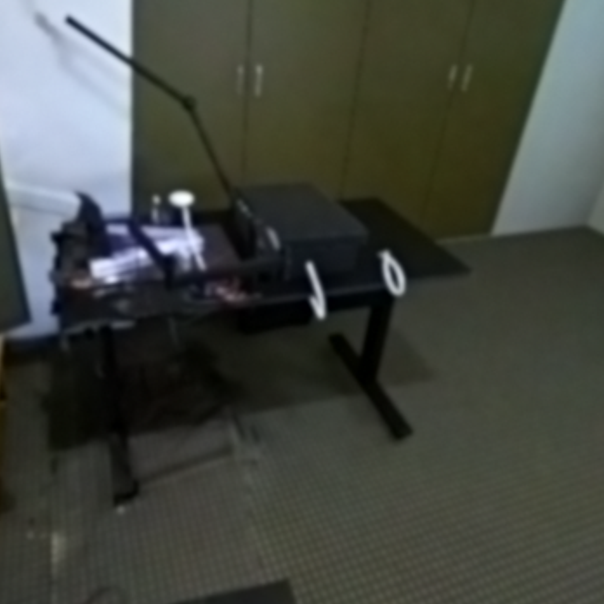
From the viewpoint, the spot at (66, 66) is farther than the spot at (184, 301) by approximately 1.4 ft.
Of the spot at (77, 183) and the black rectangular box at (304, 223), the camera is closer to the black rectangular box at (304, 223).
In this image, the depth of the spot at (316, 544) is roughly 5.3 ft.
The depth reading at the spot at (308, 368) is 7.6 ft.
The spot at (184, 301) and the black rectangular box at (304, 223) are 1.4 ft apart.
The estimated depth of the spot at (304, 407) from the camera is 6.9 ft.
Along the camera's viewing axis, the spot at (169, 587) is 4.8 ft out.
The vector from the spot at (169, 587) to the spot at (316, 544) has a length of 1.5 ft.
